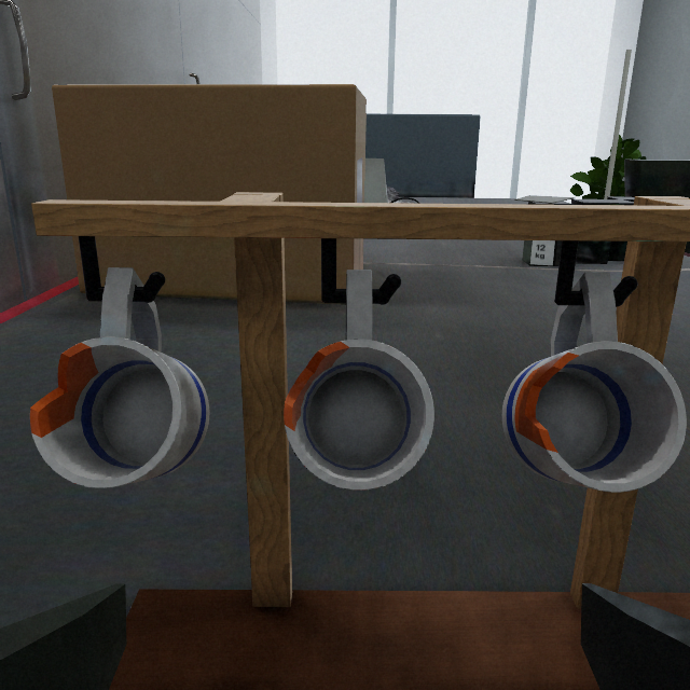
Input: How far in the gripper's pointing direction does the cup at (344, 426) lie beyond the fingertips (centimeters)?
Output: 17.5 centimeters.
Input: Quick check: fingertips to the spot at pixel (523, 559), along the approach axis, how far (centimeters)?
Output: 29.6 centimeters.
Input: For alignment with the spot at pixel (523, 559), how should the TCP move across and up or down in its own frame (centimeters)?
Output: Right by 11.9 centimeters, then down by 11.7 centimeters.
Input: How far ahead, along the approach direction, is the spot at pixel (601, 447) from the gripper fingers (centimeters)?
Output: 17.3 centimeters.
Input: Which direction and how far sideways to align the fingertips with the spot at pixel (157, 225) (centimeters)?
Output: Left by 7.1 centimeters.
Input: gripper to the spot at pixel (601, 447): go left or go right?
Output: Right.
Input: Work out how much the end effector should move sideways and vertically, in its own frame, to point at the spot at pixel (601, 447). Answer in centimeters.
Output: Right by 11.5 centimeters, then down by 1.2 centimeters.
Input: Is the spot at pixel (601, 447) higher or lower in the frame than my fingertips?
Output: Higher.
